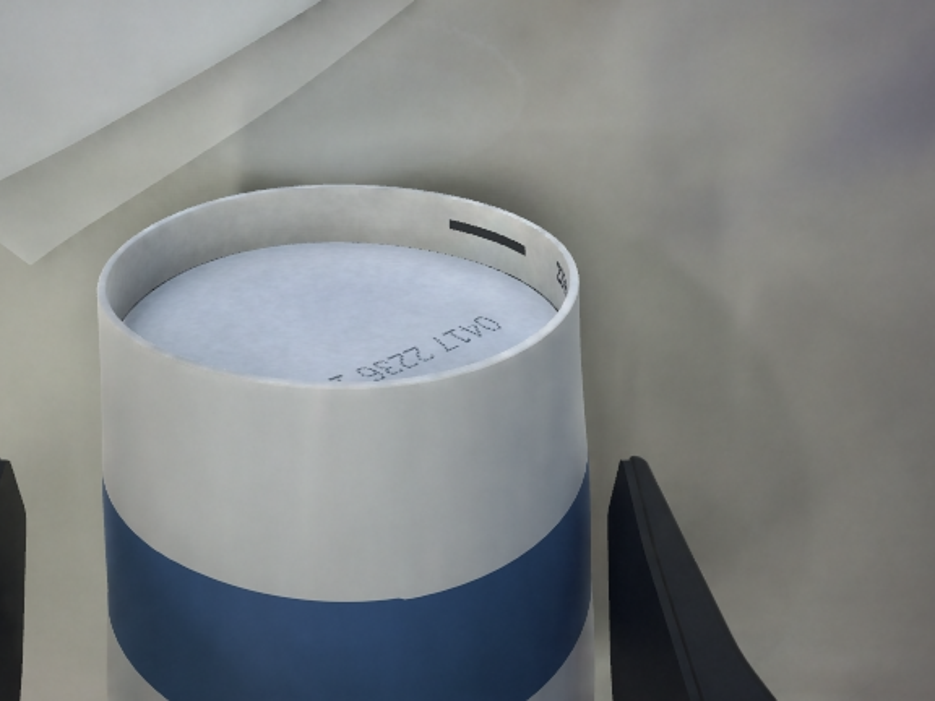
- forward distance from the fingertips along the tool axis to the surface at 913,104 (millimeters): 48
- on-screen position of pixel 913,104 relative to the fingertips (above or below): above
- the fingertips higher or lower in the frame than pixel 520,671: higher
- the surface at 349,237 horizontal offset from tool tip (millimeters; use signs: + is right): 4
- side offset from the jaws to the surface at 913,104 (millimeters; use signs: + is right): 83
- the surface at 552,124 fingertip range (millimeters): 63
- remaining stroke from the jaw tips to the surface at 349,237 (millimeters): 44
